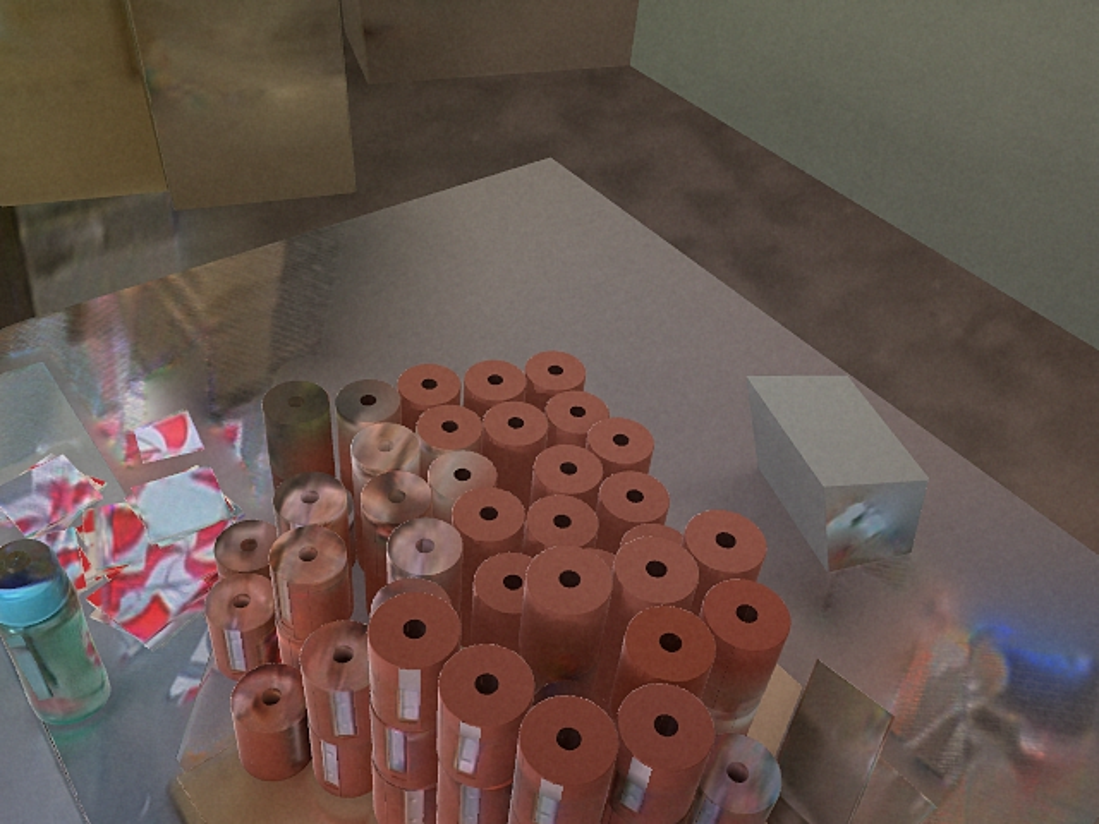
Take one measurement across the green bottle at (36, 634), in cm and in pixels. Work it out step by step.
True span ≈ 7.7 cm
Endpoints: (5, 646), (83, 617)
Span in the image = sqrt((83 - 5)^2 + (646 - 617)^2) = 83 px
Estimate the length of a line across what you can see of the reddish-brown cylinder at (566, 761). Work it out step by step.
True span ≈ 7.6 cm
Endpoints: (517, 756), (614, 767)
Span in the image = sqrt((614 - 517)^2 + (767 - 756)^2) = 98 px
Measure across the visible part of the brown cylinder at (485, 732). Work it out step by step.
True span ≈ 12.4 cm
Endpoints: (485, 644), (485, 787)
Span in the image = 787 - 644 = 143 px
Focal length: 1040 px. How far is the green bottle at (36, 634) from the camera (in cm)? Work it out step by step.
Distance from the camera = focal length * true span / span in the image = 1040 * 7.7 / 83 = 96.5 cm
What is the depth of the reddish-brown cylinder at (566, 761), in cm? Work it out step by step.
Distance from the camera = focal length * true span / span in the image = 1040 * 7.6 / 98 = 80.7 cm
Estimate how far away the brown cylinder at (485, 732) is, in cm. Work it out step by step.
Distance from the camera = focal length * true span / span in the image = 1040 * 12.4 / 143 = 90.2 cm
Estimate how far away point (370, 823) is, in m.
1.062
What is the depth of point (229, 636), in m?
1.130
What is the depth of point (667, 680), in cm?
86.5
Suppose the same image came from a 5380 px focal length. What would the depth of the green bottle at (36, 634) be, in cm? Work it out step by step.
Distance from the camera = focal length * true span / span in the image = 5380 * 7.7 / 83 = 499.1 cm
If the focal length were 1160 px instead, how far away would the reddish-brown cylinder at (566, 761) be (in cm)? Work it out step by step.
Distance from the camera = focal length * true span / span in the image = 1160 * 7.6 / 98 = 90.0 cm
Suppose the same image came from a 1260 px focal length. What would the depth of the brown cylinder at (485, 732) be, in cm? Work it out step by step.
Distance from the camera = focal length * true span / span in the image = 1260 * 12.4 / 143 = 109.3 cm
